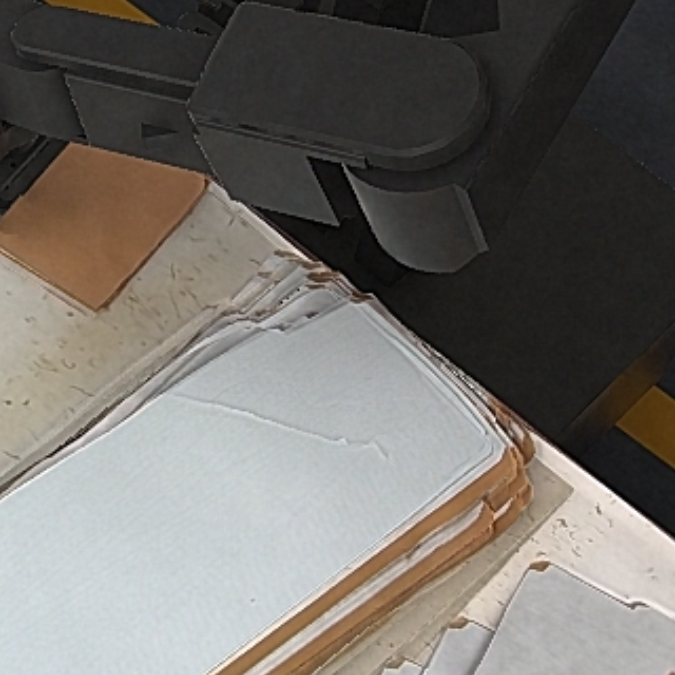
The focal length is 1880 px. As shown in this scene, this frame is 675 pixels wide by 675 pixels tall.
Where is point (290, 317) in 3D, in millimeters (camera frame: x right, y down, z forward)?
(-33, -14, 1318)

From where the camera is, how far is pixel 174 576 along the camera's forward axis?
119.6 centimetres

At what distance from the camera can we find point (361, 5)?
1719 mm

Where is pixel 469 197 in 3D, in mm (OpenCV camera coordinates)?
(70, -75, 1002)

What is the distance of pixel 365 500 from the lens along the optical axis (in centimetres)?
124.4

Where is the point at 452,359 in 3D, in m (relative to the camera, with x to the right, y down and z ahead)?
(0.117, 0.022, 1.941)

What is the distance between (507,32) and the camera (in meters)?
1.036

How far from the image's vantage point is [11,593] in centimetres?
117.3

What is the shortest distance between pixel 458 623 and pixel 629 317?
82.5 centimetres

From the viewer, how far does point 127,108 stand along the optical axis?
1.110 m

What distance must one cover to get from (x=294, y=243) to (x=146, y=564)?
294mm

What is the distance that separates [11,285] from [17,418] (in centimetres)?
10.8

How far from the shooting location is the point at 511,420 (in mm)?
1314

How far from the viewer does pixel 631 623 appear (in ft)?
4.126

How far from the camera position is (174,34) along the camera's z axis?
1.107 meters
